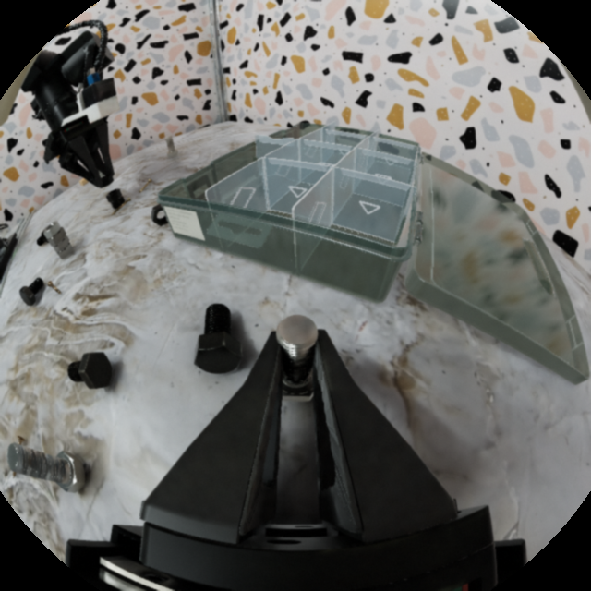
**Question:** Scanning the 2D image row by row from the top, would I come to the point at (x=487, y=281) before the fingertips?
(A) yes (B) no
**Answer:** A

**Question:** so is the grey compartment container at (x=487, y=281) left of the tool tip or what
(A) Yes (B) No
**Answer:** B

